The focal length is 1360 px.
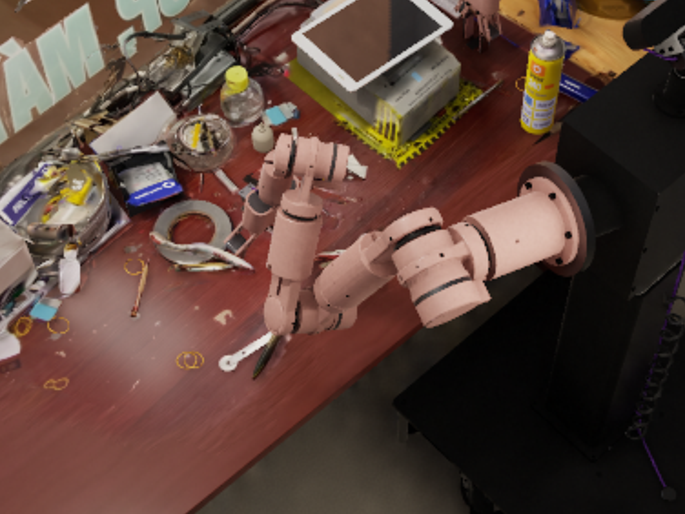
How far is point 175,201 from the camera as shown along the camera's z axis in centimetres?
247.4

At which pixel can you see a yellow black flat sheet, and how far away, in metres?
[472, 90], 2.601 metres

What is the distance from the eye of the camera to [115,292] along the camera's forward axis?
2.371 m

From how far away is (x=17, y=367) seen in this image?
2296mm

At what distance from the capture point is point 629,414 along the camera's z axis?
8.767 ft

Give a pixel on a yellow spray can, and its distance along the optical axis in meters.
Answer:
(547,84), 2.423 meters

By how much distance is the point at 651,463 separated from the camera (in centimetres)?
264.3

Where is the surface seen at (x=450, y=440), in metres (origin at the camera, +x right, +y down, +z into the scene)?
(0.214, 0.361, 2.682)

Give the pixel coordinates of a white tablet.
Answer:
(399, 20)

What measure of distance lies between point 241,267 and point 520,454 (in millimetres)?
700

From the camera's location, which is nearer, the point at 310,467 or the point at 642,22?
the point at 642,22

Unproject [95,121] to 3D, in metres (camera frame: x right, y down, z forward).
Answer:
(-0.454, -0.250, 2.523)

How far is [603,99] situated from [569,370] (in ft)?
2.474

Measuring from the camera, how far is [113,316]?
2.345 m

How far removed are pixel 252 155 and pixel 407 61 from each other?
33.7 cm

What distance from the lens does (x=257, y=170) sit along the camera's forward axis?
250.8 centimetres

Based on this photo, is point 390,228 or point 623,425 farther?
point 623,425

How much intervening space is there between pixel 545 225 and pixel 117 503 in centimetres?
82.2

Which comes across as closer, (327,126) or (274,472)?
(327,126)

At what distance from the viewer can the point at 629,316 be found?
7.312 feet
